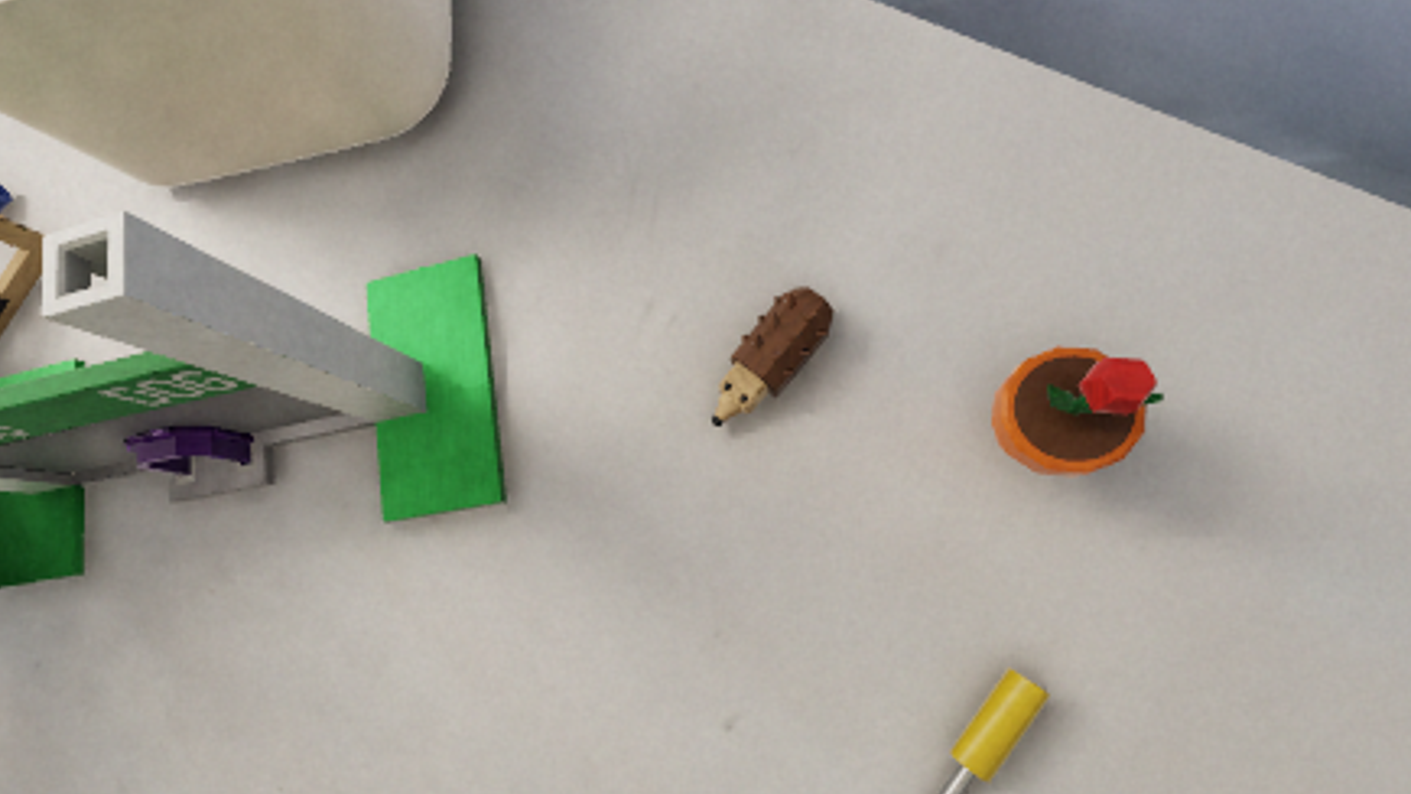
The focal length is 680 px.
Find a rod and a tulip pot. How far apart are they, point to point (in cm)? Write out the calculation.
Rod: pixel (1015, 694), depth: about 25.5 cm
Tulip pot: pixel (1048, 411), depth: about 24.1 cm
Offset across the image: about 10.6 cm
Depth offset = 25.5 - 24.1 = 1.4 cm
Straight-line distance = sqrt(offset across the image^2 + depth offset^2) = sqrt(10.6^2 + 1.4^2) = 10.7 cm
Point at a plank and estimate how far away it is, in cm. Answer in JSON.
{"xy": [105, 398], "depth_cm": 28.5}
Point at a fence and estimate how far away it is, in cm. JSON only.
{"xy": [434, 444], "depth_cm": 34.0}
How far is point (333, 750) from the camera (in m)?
0.34
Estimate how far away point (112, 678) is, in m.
0.38
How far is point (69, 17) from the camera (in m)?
0.27
